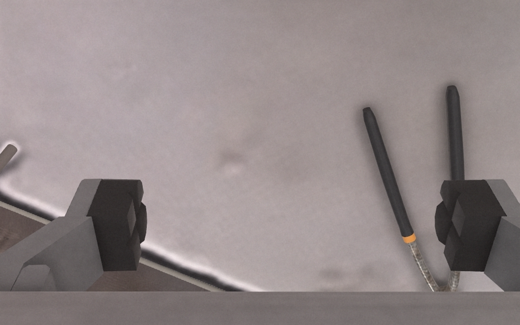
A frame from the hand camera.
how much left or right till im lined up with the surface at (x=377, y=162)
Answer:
right: 7.5 centimetres
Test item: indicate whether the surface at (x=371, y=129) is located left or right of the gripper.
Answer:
right
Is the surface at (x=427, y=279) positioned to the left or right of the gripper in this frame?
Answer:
right
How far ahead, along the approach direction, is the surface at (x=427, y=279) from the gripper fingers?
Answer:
19.5 centimetres
